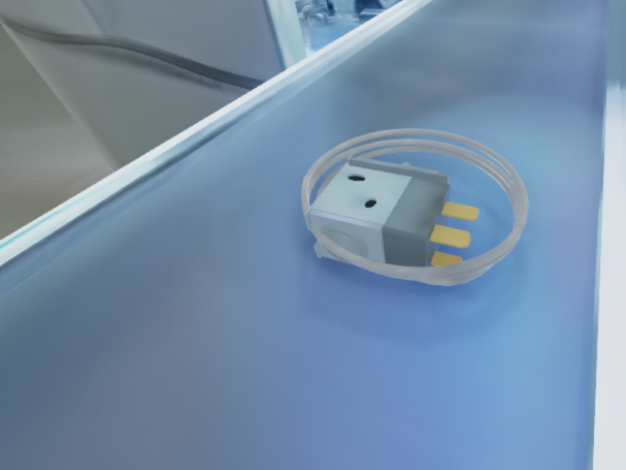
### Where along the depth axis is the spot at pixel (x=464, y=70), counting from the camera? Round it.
About 0.23 m

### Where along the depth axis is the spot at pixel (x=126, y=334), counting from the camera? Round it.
About 0.12 m

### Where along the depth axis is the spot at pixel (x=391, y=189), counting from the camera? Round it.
About 0.11 m

